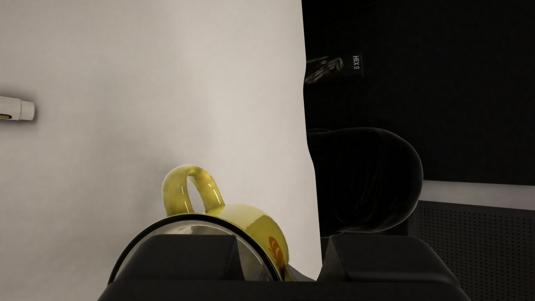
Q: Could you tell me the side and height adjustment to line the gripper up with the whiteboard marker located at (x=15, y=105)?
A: 17.3 centimeters left and 9.7 centimeters up, roughly.
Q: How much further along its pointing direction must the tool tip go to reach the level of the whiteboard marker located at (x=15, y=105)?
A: Roughly 4.2 centimeters ahead of the tips.
